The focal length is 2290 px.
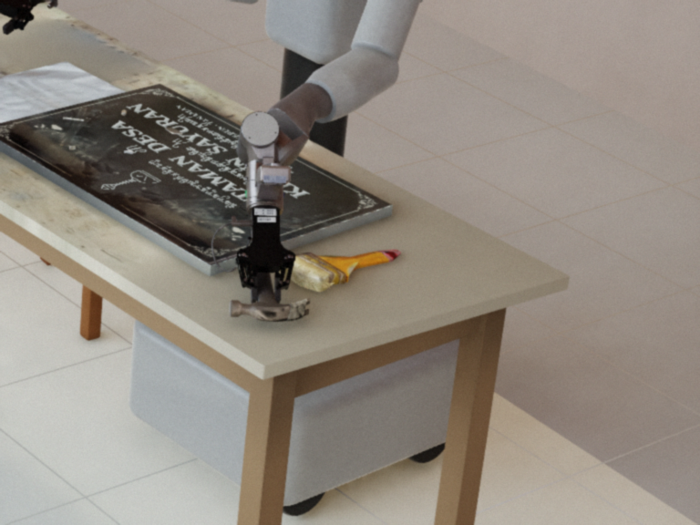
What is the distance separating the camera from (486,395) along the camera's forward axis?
379.6cm

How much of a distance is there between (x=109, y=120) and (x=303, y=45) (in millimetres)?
374

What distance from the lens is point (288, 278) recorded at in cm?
349.0

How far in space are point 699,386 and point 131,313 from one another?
1.750 meters

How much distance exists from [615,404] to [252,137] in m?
1.598

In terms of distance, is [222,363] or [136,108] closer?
[222,363]

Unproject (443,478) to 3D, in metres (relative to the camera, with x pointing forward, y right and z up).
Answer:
(3.879, 0.158, -0.365)

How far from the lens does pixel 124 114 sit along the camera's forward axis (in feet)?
13.366

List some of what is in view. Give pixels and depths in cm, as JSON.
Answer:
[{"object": "orange paint brush", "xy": [305, 268], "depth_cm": 359.5}]

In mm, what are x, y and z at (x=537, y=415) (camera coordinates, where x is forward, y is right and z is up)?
(4802, 392, -320)

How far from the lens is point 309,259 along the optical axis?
3.639 m

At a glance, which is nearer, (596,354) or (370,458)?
(370,458)

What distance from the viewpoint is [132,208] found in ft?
12.258

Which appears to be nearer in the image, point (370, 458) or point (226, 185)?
point (226, 185)

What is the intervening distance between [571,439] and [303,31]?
3.716ft

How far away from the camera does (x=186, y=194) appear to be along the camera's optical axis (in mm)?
3805

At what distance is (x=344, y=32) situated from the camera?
13.434ft

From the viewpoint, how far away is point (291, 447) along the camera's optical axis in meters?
4.219
